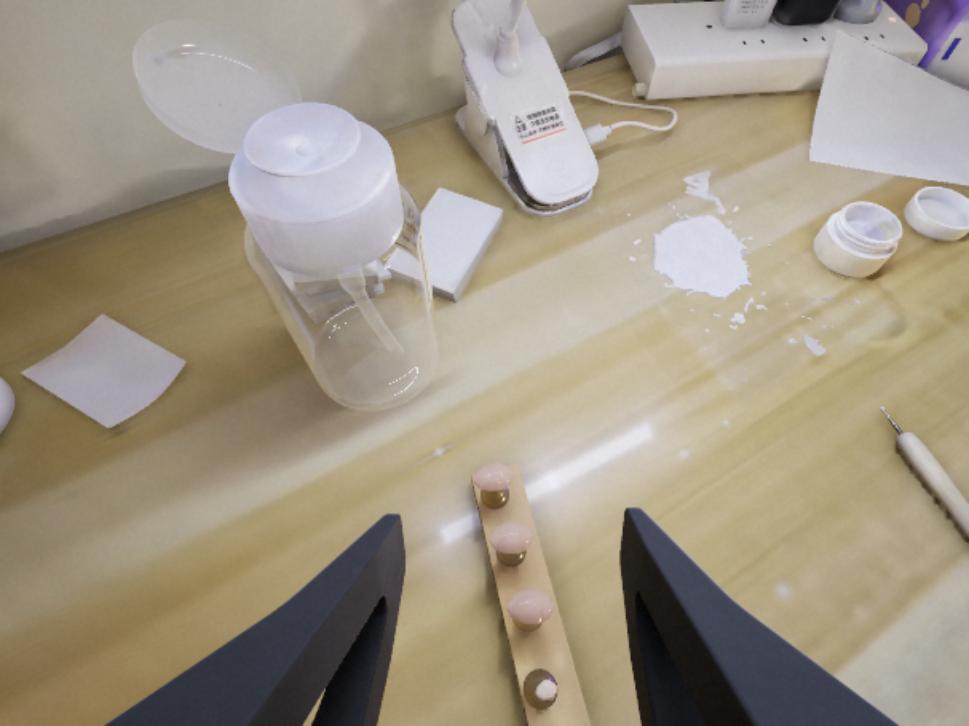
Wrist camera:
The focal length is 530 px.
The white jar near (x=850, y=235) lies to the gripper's right.
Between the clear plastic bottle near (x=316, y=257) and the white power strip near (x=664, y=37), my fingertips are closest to the clear plastic bottle.
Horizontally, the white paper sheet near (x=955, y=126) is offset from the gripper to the right.
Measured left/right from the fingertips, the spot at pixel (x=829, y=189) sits eighteen centimetres to the right.
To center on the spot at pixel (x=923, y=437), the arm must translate right.
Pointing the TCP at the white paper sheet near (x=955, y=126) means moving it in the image up.
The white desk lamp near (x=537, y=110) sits twenty-five centimetres from the gripper's fingertips.
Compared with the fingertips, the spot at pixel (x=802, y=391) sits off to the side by thirteen centimetres to the right.
